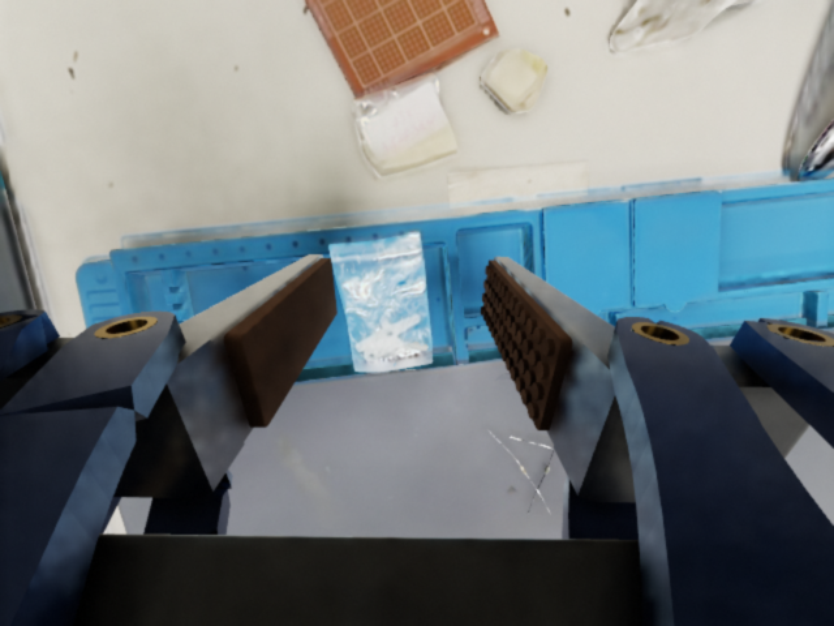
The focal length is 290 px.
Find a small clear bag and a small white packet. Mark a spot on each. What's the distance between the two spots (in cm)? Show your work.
Small clear bag: pixel (386, 287), depth ≈ 13.3 cm
Small white packet: pixel (383, 131), depth ≈ 13.2 cm
Difference across the image ≈ 7.1 cm
Depth difference = 13.3 - 13.2 = 0.1 cm
Total distance = √(difference across the image² + depth difference²) = √(7.1² + 0.1²) = 7.1 cm
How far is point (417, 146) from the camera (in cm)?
13.4
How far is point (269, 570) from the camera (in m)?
0.018
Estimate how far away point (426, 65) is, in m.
0.132
